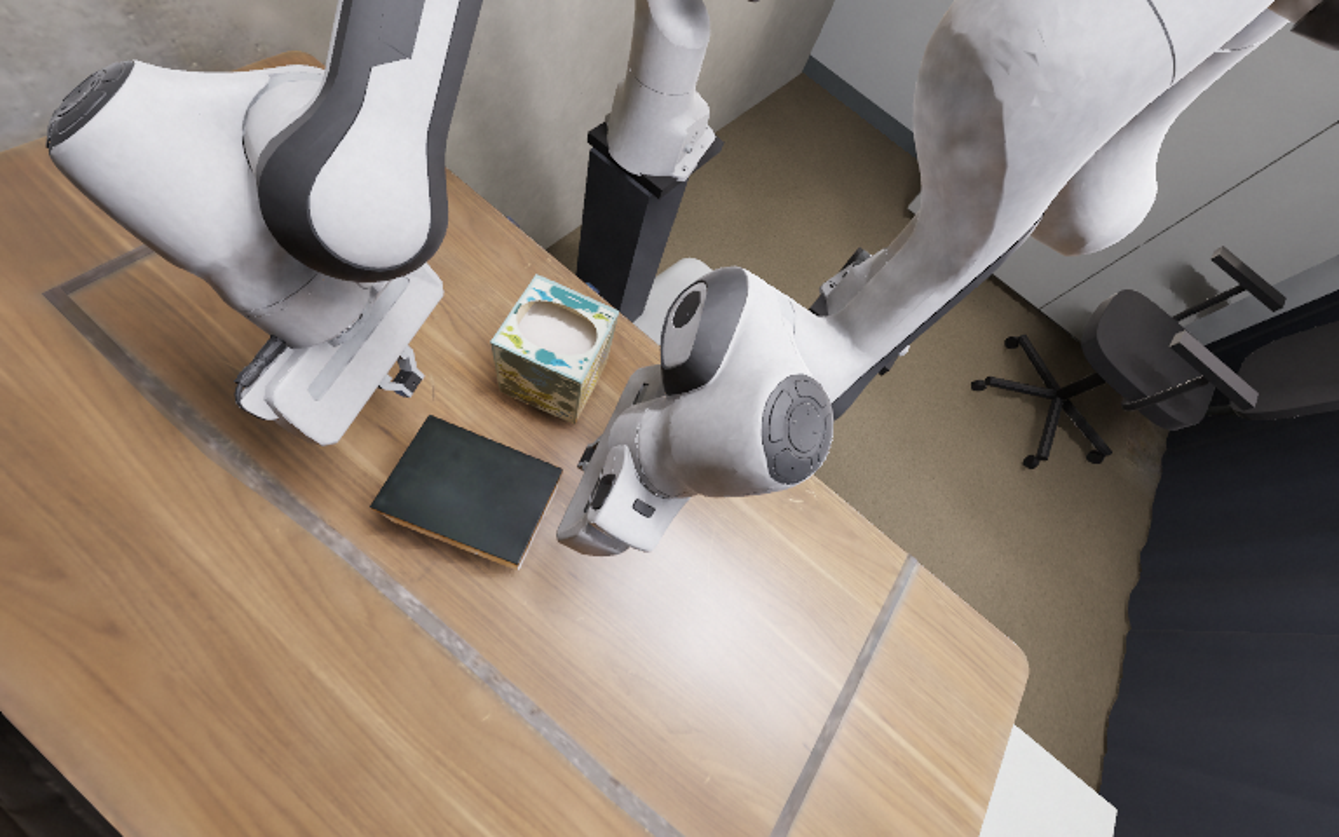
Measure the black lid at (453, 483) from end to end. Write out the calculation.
True span: about 16.1 cm
Edges: (399, 461), (541, 519)
Span in pixels = sqrt((541 - 399)^2 + (519 - 461)^2) = 153 px
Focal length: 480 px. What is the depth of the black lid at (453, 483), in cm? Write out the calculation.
Depth = focal length * true span / span in pixels = 480 * 16.1 / 153 = 50.5 cm
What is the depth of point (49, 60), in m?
0.602
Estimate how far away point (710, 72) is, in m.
1.919
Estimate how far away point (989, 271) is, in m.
0.334
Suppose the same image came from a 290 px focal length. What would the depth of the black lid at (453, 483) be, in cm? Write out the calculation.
Depth = focal length * true span / span in pixels = 290 * 16.1 / 153 = 30.5 cm
